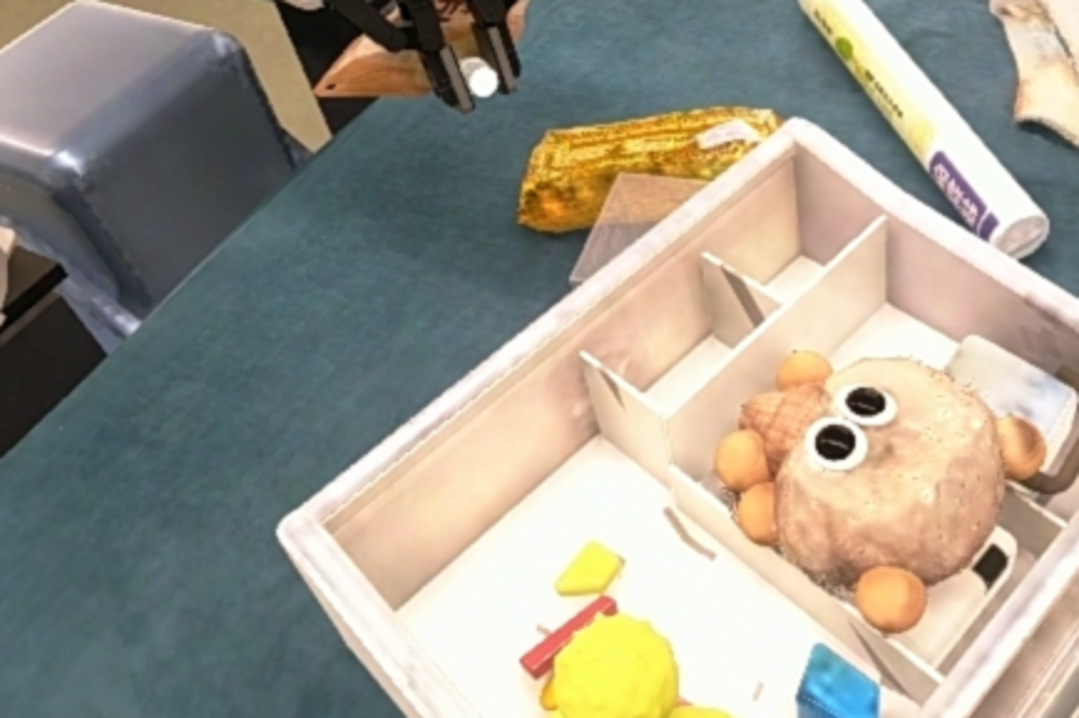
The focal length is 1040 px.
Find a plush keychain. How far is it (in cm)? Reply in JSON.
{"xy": [906, 465], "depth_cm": 26.4}
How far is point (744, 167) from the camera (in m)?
0.347
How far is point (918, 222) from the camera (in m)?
0.337
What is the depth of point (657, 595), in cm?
30.5
